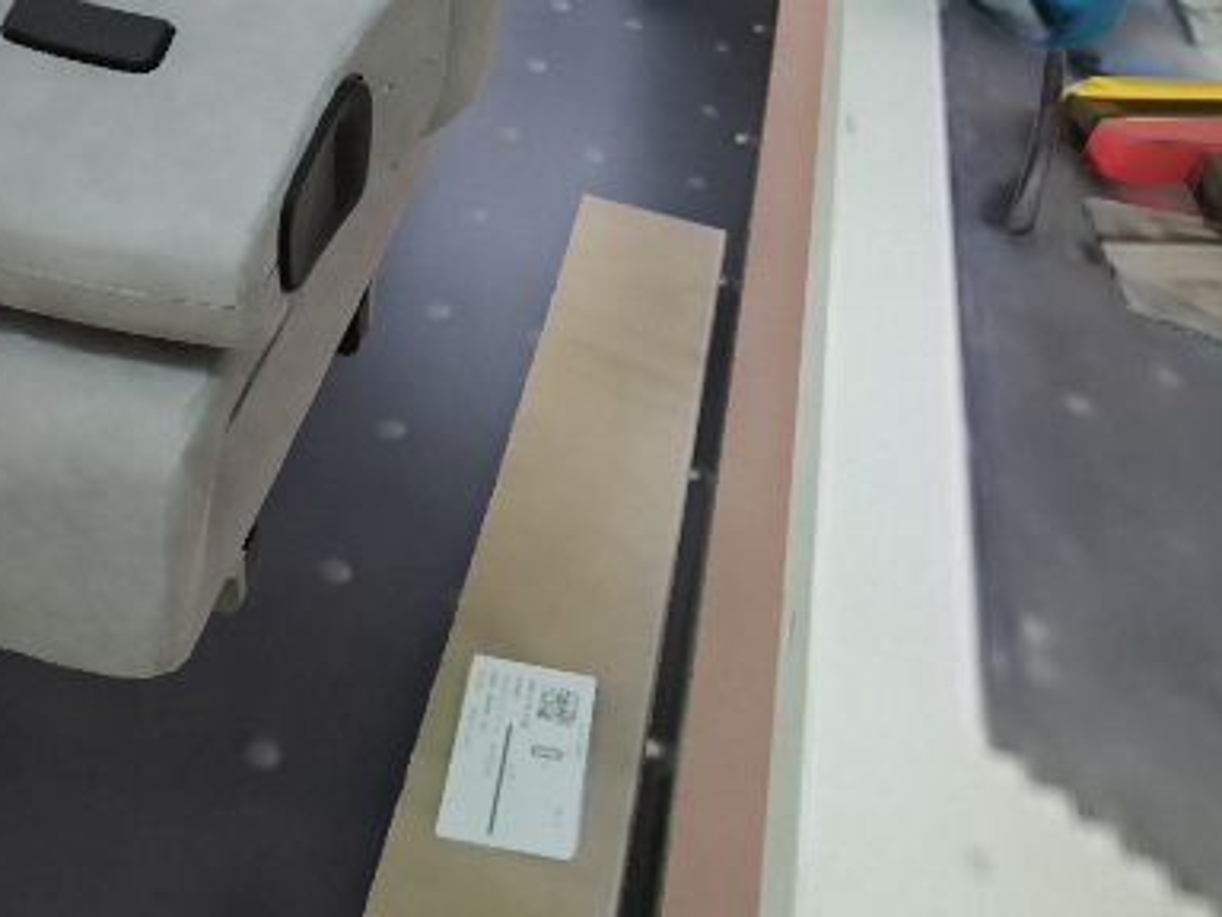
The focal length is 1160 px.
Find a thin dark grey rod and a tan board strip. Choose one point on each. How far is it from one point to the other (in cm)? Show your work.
Thin dark grey rod: pixel (1026, 192), depth ≈ 38.8 cm
Tan board strip: pixel (558, 625), depth ≈ 38.8 cm
Gap in the image plane ≈ 21.4 cm
Depth gap = 38.8 - 38.8 = 0.0 cm
Distance = √(gap in the image plane² + depth gap²) = √(21.4² + 0.0²) = 21.4 cm
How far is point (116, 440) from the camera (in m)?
0.17
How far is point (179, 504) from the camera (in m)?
0.17
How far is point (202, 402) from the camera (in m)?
0.17
